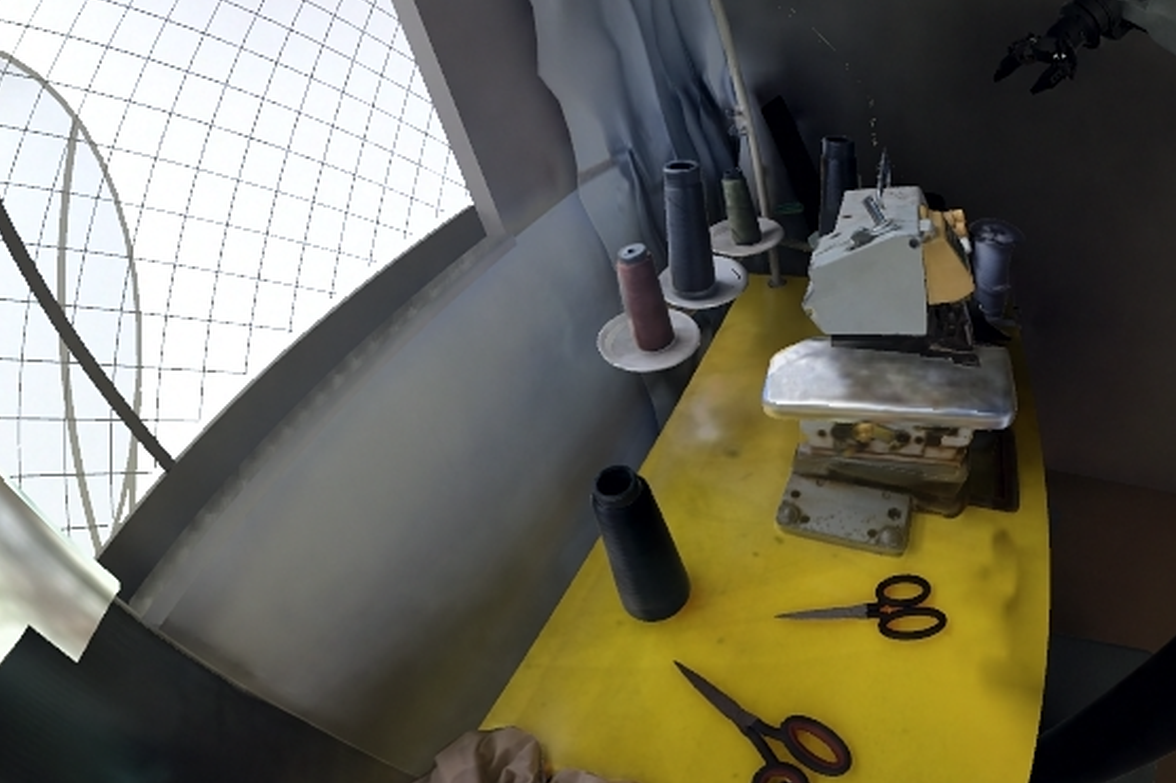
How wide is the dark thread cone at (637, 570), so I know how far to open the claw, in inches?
approximately 2.2 inches
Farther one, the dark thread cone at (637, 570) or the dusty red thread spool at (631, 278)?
the dusty red thread spool
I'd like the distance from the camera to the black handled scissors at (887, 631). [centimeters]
approximately 38.5 centimeters
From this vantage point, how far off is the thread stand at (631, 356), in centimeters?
approximately 60.6 centimeters
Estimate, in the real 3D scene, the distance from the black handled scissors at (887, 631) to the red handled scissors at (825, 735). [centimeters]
approximately 11.1 centimeters
